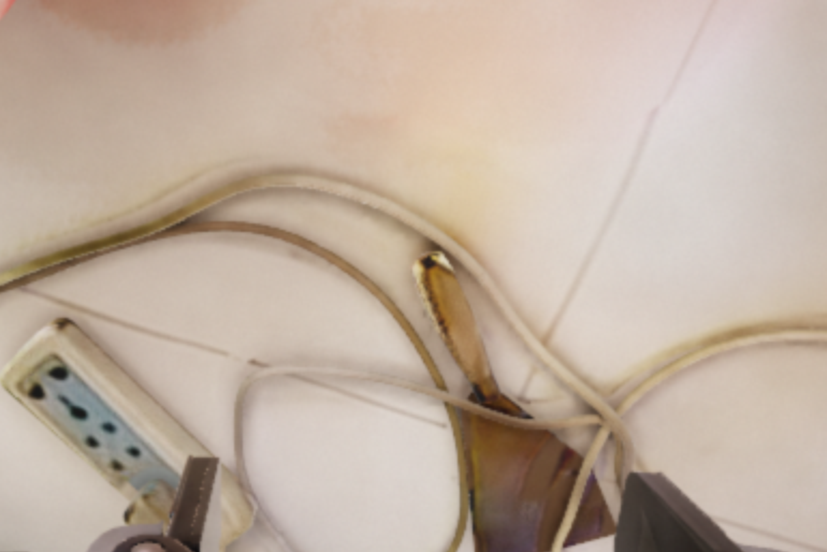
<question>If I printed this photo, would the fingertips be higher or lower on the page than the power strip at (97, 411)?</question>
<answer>lower</answer>
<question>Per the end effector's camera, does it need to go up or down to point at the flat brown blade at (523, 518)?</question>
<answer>down</answer>
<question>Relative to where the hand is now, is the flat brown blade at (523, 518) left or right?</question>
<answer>right</answer>
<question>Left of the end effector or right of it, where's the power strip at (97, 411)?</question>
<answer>left</answer>
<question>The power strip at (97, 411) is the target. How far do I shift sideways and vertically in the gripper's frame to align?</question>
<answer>14.4 centimeters left, then 7.4 centimeters down</answer>
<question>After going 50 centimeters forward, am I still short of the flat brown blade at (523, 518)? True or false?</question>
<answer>false</answer>
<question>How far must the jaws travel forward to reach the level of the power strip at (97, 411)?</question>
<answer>approximately 24.7 centimeters</answer>
